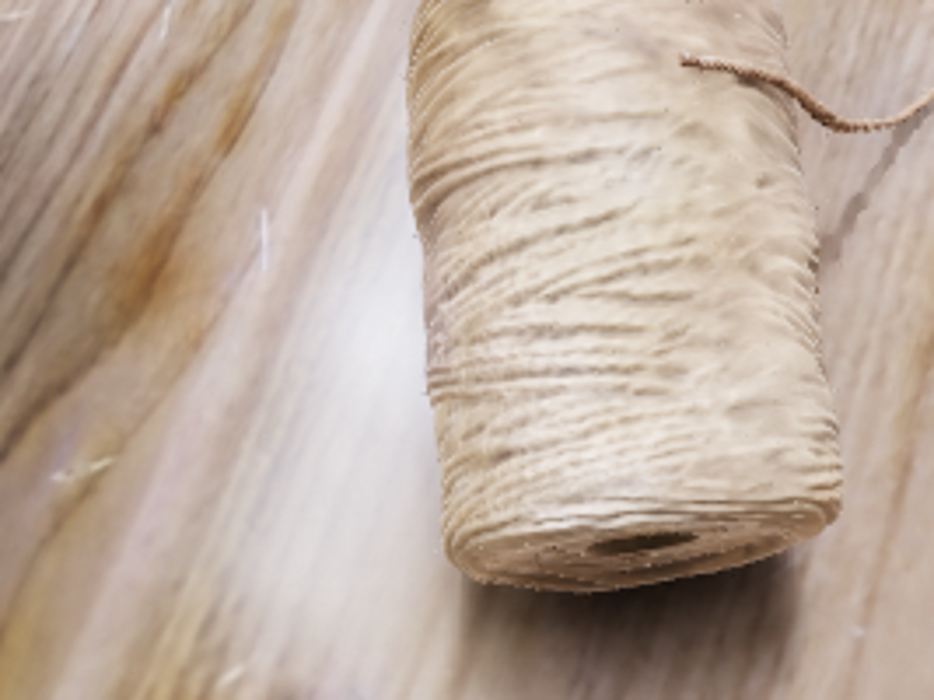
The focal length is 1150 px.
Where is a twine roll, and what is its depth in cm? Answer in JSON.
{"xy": [659, 411], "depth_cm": 16.6}
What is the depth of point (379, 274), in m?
0.25
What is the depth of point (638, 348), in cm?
16.8
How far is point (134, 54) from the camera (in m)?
0.26
